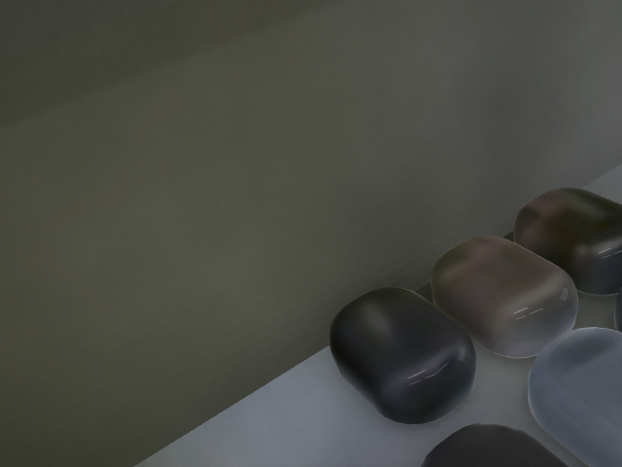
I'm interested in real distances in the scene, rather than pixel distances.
Question: What is the Euclidean distance between the point at 357,303 and the point at 558,248? Roughly is fine.
Answer: 7 inches

Question: Does the point at 347,313 lie beyond 36 inches of the camera? Return a boolean.
Answer: False

Question: How far does the point at 558,248 lie from the point of view of this shot? Roughly is fine.
Answer: 20 inches

Question: Depth reading at the point at 369,334? Roughly is fine.
Answer: 18 inches

Question: How far apart, point to point, are the black rounded block at 400,374 and the point at 536,230? Roughly is fine.
Answer: 8 inches

Question: Compute the depth of the black rounded block at 400,374 in camera coordinates. Roughly is fine.
Answer: 16 inches

Question: Looking at this photo, what's the depth of the point at 536,230? Roughly is fine.
Answer: 20 inches

